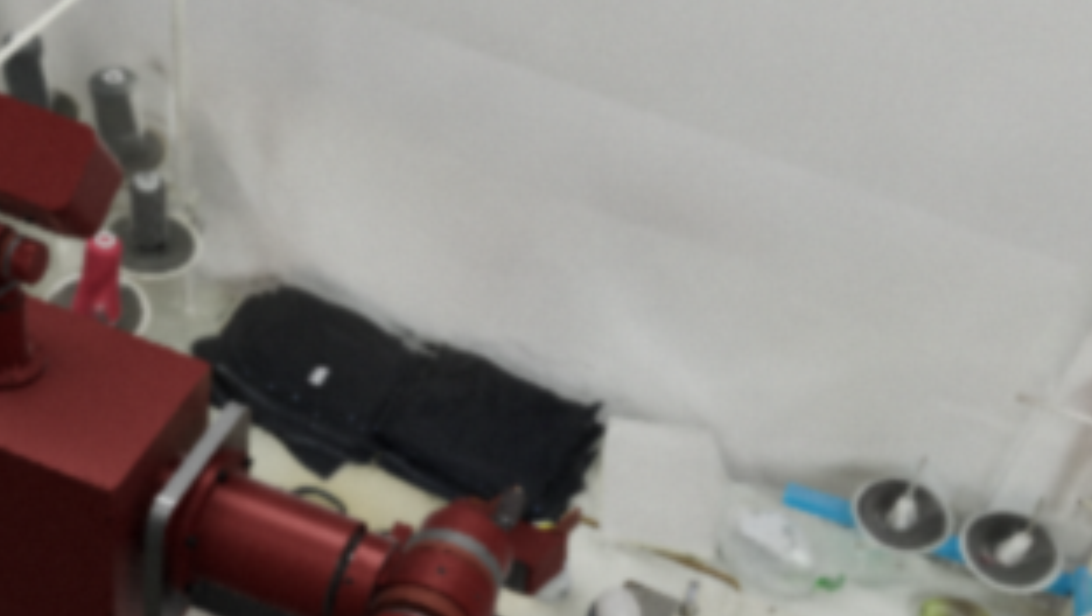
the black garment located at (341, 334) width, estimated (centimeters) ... 21
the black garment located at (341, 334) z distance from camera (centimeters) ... 207
